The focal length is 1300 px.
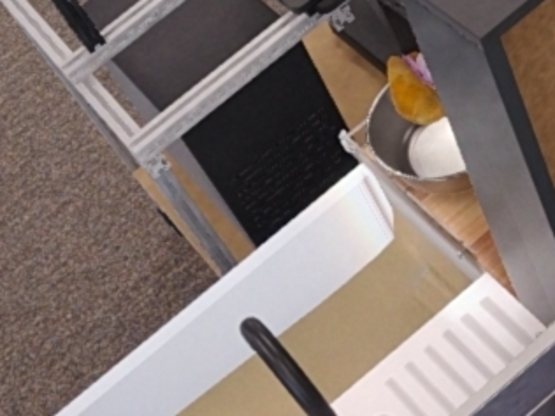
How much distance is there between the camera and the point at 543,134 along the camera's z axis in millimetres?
746

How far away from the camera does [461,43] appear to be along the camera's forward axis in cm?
63.3

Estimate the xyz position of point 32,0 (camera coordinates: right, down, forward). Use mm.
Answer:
(-420, -354, 2199)

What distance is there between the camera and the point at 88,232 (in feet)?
6.081

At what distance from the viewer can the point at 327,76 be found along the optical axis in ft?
5.311

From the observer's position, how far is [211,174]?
1.349m

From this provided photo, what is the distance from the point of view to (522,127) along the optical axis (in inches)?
26.14

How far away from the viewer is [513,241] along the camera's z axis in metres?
0.825

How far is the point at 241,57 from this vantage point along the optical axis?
1.177 metres

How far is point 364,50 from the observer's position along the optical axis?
157.6 centimetres

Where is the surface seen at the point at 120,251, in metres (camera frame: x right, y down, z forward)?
(-0.218, 0.060, 1.812)
